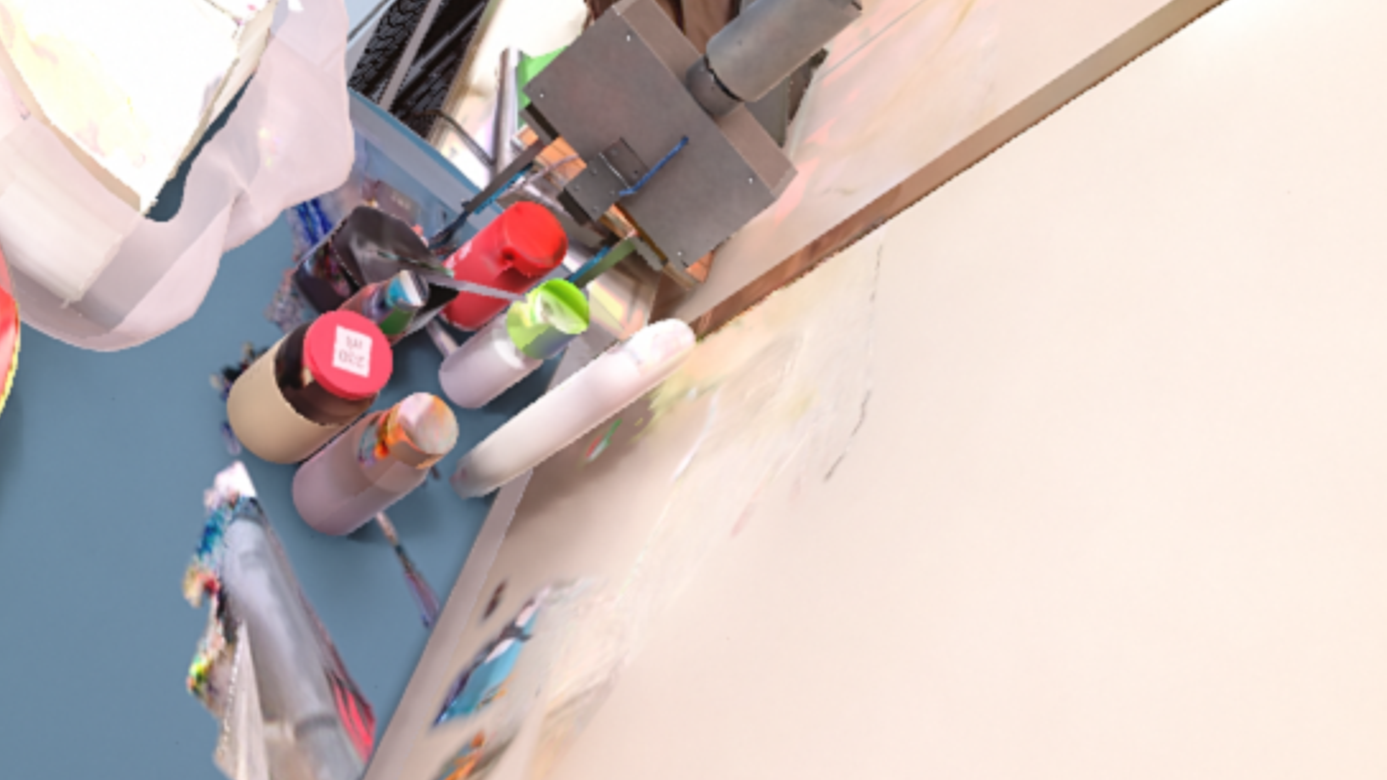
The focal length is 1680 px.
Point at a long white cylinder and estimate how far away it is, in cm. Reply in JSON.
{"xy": [613, 391], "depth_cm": 92.7}
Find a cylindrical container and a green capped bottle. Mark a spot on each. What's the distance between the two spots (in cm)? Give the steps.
Cylindrical container: pixel (358, 480), depth ≈ 90.6 cm
Green capped bottle: pixel (493, 345), depth ≈ 101.3 cm
Gap in the image plane ≈ 9.2 cm
Depth gap = 101.3 − 90.6 = 10.7 cm
Straight-line distance = √(gap in the image plane² + depth gap²) = √(9.2² + 10.7²) = 14.1 cm
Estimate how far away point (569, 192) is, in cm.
96.2
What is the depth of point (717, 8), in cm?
141.3
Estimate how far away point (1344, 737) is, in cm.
45.9
